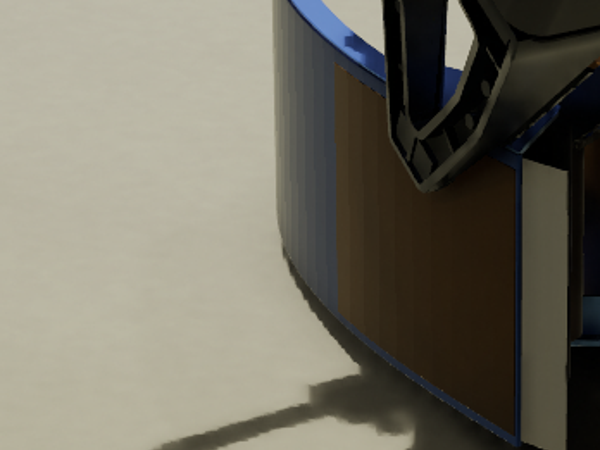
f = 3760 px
- Let me know how far beyond pixel (587, 16) pixel (597, 325) sits along the viewing direction. Answer in millimeters.
- 114 millimeters
- Let me know how far beyond pixel (502, 292) pixel (225, 200) sits along the viewing direction. Answer in millimeters.
- 124 millimeters
- Let me know how far beyond pixel (293, 143) pixel (133, 19) sits along the viewing direction. Answer in millimeters.
- 142 millimeters
- Based on this photo, what's the distance between pixel (597, 325) and pixel (502, 292)? Answer in millimeters.
- 53 millimeters
